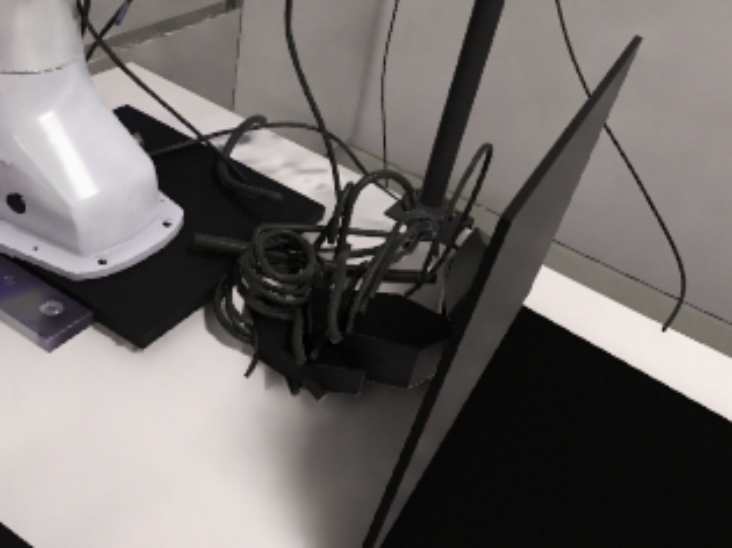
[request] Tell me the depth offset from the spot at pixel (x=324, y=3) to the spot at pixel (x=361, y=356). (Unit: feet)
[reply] -3.8
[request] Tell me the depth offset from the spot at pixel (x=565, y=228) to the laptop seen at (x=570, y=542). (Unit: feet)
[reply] -5.0
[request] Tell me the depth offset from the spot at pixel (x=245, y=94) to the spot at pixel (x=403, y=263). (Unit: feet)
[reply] -2.9
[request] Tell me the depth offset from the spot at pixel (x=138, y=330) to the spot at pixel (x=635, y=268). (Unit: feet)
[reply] 4.6
